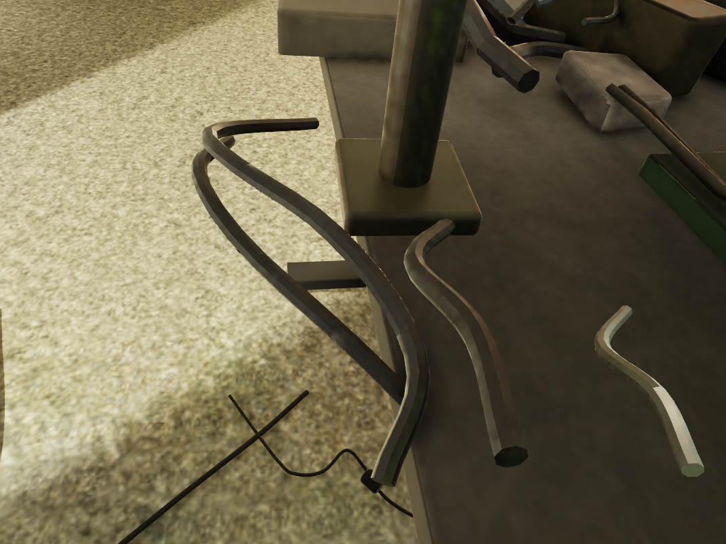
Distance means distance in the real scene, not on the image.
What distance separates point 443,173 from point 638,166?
0.377ft

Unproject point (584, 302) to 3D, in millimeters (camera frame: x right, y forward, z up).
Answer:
(83, 198, -11)

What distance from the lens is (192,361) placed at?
3.434ft

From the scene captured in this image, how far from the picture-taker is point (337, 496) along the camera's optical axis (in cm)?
87.9

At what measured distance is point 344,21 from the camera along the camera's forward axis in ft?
1.064

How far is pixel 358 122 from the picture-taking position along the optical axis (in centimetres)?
28.2

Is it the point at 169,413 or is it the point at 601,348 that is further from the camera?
the point at 169,413

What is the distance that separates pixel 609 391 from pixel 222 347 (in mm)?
984

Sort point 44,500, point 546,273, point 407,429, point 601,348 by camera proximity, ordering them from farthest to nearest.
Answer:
1. point 44,500
2. point 546,273
3. point 601,348
4. point 407,429

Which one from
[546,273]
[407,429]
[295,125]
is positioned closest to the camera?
[407,429]

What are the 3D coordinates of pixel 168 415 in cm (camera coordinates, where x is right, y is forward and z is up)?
(-35.2, 95.9, -25.9)

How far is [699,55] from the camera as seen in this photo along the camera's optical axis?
1.031 feet

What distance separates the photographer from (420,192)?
0.220 meters

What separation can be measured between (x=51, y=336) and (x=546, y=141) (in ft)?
3.542

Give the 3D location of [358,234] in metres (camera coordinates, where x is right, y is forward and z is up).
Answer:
(-0.002, 0.211, 0.015)

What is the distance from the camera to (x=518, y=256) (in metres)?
0.214

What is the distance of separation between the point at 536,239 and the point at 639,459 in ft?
0.318

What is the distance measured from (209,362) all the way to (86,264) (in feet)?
1.364

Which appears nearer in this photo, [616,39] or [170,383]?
[616,39]

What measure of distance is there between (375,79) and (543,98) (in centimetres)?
10.3

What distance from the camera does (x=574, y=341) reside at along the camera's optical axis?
18.4 centimetres

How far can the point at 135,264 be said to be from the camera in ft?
4.017

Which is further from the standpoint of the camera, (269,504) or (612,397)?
(269,504)
